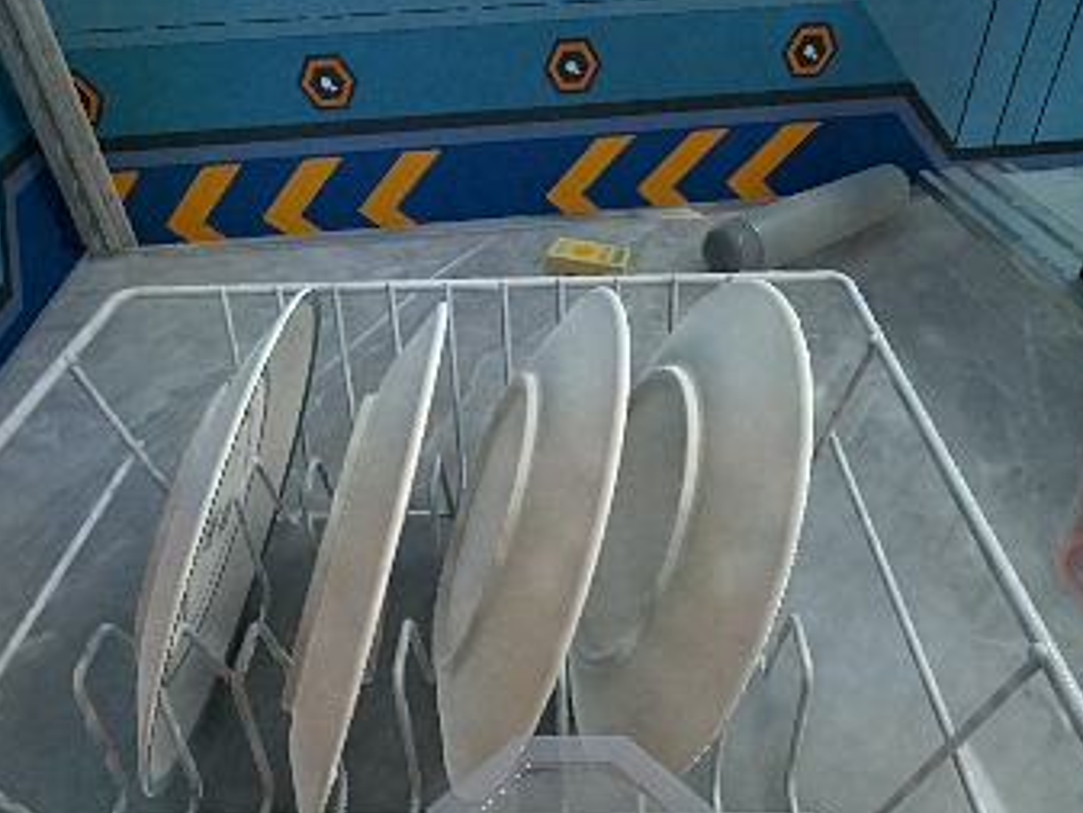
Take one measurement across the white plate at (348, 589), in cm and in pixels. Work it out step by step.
Real span ≈ 13.3 cm
Edge pixels: (295, 785), (412, 338)
Apparent span = √((412 - 295)² + (785 - 338)²) = 462 px
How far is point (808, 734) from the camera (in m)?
0.314
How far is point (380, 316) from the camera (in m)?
0.563
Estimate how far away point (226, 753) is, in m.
0.315
